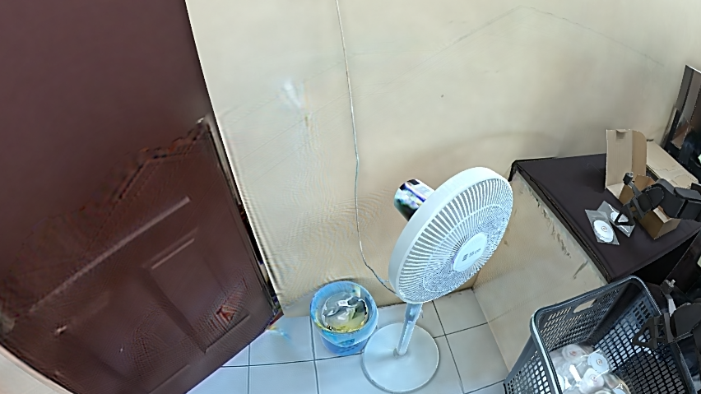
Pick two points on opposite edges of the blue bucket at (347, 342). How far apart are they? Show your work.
True span ~ 24.8 cm
Edges: (317, 330), (375, 302)
Span in pixels = sqrt((375 - 317)**2 + (330 - 302)**2) = 64 px
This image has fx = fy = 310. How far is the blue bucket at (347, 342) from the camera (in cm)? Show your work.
Distance from the camera = focal length * true span / span in pixels = 310 * 24.8 / 64 = 120.1 cm
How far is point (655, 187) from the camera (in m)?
0.472
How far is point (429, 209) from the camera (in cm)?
54.0
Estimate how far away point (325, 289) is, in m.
1.253
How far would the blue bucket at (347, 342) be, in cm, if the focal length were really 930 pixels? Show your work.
Distance from the camera = focal length * true span / span in pixels = 930 * 24.8 / 64 = 360.4 cm
